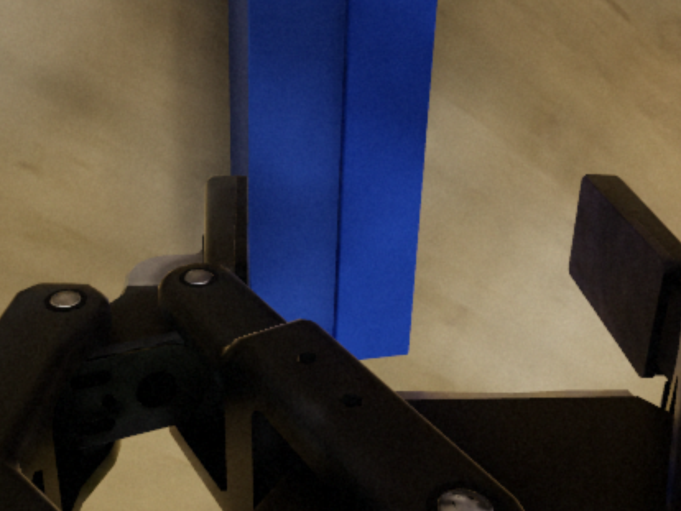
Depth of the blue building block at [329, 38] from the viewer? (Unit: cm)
Roughly 17.7cm

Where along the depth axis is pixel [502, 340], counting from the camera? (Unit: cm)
Roughly 28.0cm

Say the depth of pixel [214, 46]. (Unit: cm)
Roughly 19.8cm

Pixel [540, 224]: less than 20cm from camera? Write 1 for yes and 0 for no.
0

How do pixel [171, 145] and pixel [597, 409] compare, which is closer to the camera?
Pixel [597, 409]

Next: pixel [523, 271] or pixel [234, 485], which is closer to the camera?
Pixel [234, 485]

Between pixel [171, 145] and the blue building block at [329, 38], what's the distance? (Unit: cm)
Roughly 5.0cm

